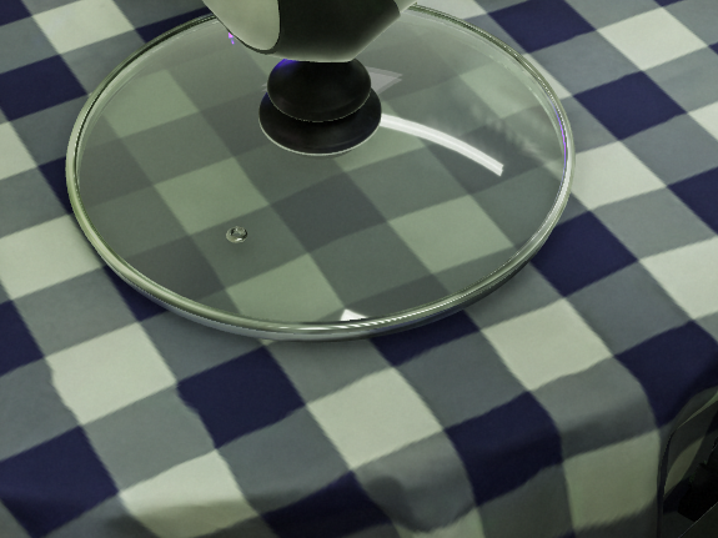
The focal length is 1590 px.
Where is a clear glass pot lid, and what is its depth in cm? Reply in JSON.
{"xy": [262, 217], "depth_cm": 72.4}
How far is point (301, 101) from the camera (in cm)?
73.9
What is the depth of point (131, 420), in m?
0.673
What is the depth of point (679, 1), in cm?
88.6
